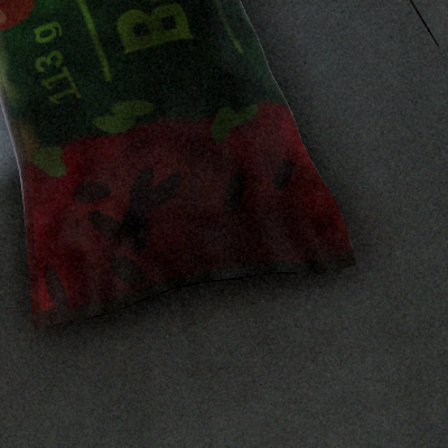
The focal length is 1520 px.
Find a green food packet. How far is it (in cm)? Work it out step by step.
Position in the image: (137, 98)
Edges: (16, 163), (292, 113)
Apparent span = sqrt((292 - 16)^2 + (163 - 113)^2) = 280 px
Actual span: about 6.2 cm
Distance from the camera = focal length * actual span / apparent span = 1520 * 6.2 / 280 = 33.7 cm
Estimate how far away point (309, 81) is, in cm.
35.5
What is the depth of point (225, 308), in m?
0.327
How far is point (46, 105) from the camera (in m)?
0.325
